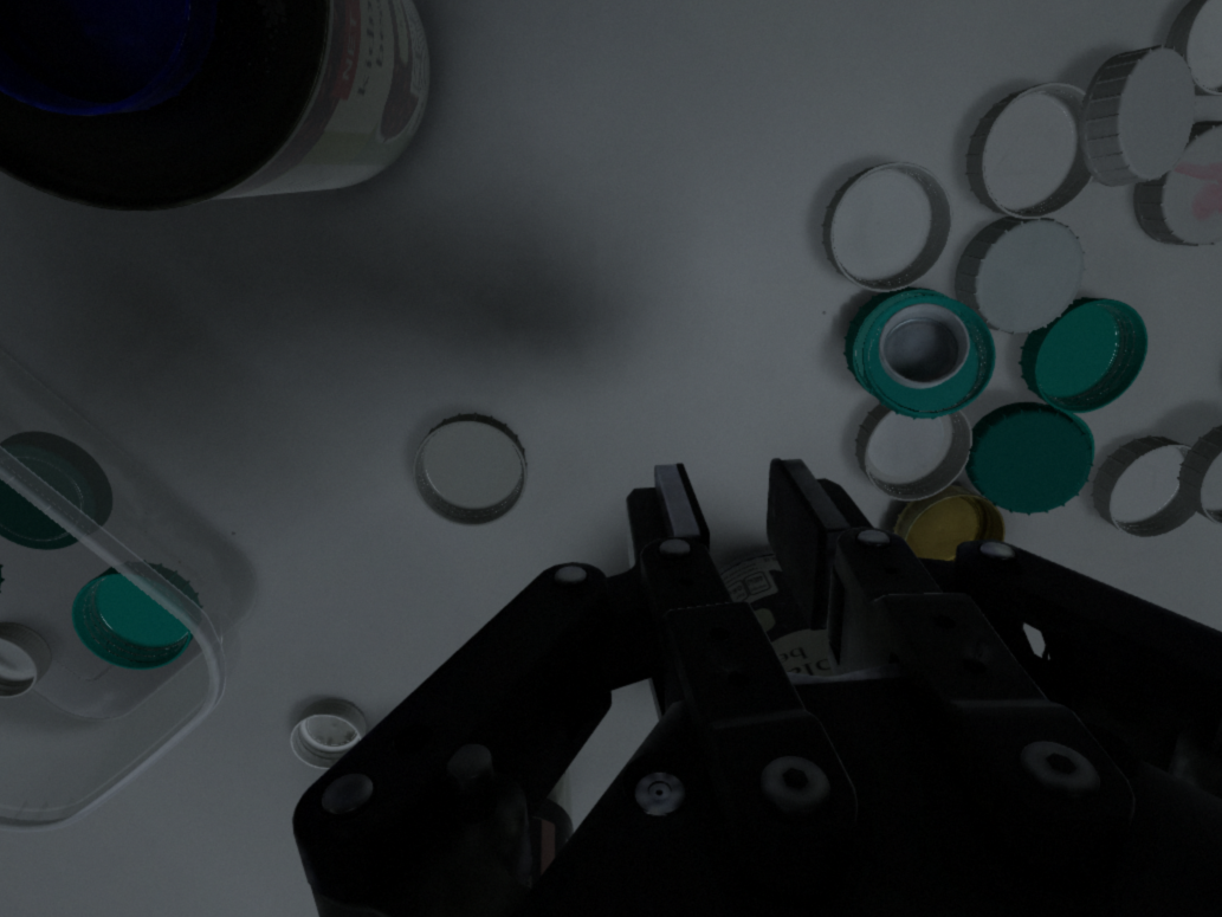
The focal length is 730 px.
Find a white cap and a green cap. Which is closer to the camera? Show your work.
White cap: pixel (1045, 165), depth ≈ 24.3 cm
Green cap: pixel (1068, 365), depth ≈ 26.9 cm
Comparison: 24.3 < 26.9
Answer: white cap
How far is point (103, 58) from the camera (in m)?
0.121
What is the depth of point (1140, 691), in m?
0.099
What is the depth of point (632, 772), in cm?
8.2
